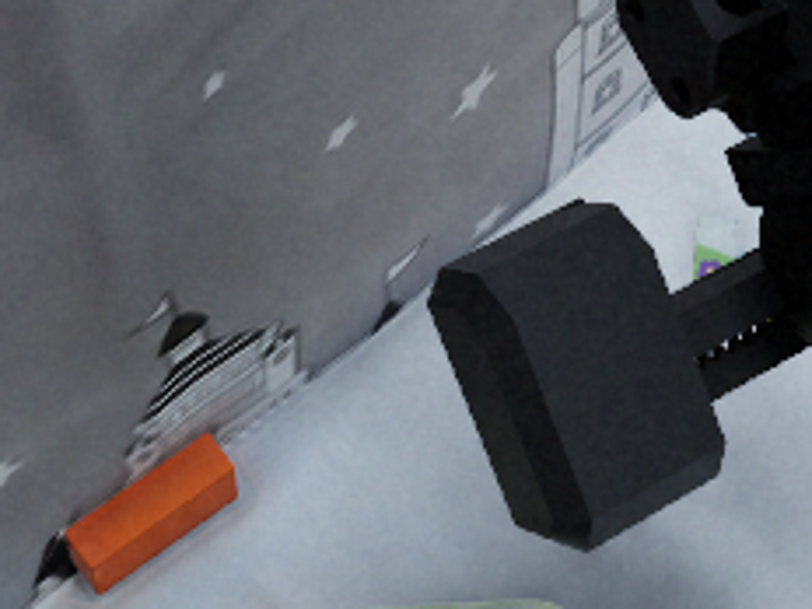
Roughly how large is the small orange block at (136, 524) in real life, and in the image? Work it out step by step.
Actual size ≈ 5.9 cm
Opposite edges: (77, 566), (230, 459)
Apparent size = √((230 - 77)² + (566 - 459)²) = 187 px
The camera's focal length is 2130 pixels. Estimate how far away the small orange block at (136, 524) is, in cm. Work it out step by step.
Distance from the camera = focal length · actual size / apparent size = 2130 · 5.9 / 187 = 67.2 cm
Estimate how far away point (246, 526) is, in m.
0.724
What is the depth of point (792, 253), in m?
0.433
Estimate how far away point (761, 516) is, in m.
0.744
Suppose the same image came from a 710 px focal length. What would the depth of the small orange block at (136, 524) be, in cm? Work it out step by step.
Distance from the camera = focal length · actual size / apparent size = 710 · 5.9 / 187 = 22.4 cm
